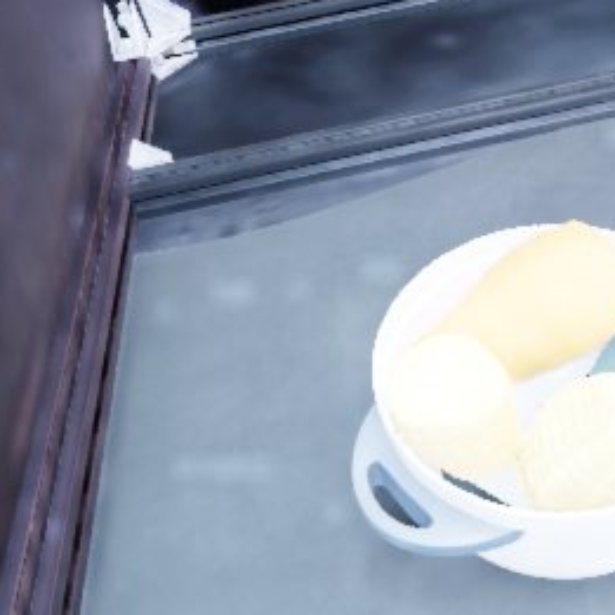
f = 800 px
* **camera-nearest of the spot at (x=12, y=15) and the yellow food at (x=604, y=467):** The yellow food at (x=604, y=467)
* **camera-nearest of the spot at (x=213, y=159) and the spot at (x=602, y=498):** The spot at (x=602, y=498)
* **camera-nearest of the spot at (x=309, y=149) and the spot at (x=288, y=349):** The spot at (x=288, y=349)
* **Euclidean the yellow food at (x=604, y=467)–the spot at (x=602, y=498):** 12mm
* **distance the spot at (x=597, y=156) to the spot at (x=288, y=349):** 186mm
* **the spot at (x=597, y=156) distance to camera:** 391mm
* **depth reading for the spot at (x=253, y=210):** 427mm
